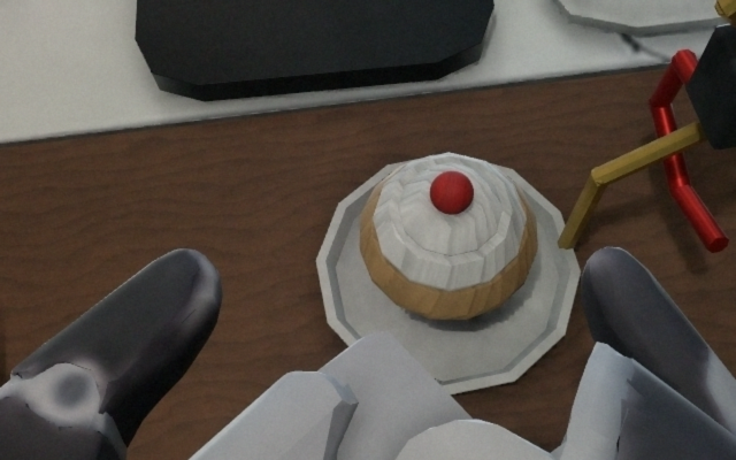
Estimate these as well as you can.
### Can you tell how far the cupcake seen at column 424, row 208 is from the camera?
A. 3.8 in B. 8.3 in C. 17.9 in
B.

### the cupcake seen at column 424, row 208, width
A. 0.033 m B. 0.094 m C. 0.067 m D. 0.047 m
D.

